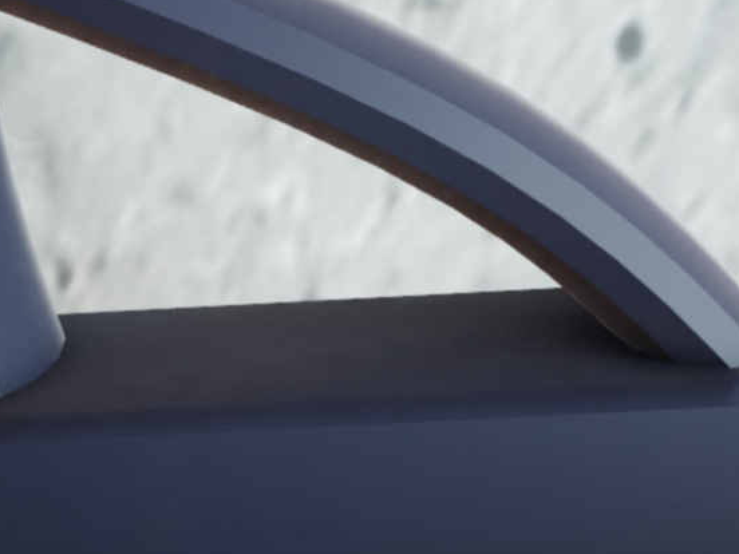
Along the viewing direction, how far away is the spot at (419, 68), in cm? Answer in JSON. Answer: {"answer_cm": 7.8}
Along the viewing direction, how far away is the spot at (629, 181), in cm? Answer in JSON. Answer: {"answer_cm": 8.4}
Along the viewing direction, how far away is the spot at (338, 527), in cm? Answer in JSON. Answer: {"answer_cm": 8.1}
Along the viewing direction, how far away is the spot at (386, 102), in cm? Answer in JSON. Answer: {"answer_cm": 7.6}
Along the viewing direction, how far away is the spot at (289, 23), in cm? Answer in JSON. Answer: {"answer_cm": 7.5}
